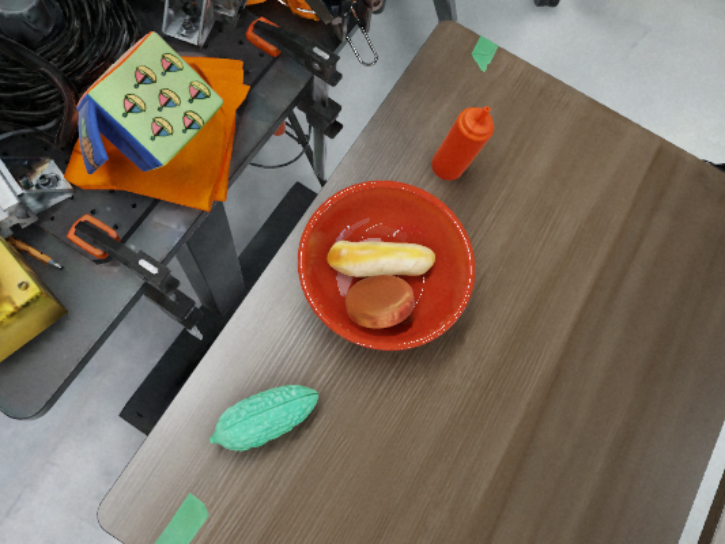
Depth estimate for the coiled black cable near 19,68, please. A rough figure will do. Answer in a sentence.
The camera is 21 inches from the coiled black cable near 19,68.
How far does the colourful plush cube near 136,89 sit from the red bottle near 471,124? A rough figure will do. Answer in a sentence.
The distance is about 11 inches.
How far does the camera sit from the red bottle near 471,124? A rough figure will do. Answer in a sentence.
It's 22 inches away.
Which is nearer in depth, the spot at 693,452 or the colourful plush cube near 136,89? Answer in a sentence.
That's the colourful plush cube near 136,89.
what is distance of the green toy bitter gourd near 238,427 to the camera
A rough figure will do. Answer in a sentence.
Its depth is about 20 inches.
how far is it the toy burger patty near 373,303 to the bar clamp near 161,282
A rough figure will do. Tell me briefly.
About 7 inches apart.
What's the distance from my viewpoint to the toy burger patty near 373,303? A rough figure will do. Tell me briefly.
Depth: 21 inches.
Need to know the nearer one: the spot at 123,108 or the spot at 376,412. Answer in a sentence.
Pretty sure it's the spot at 123,108.
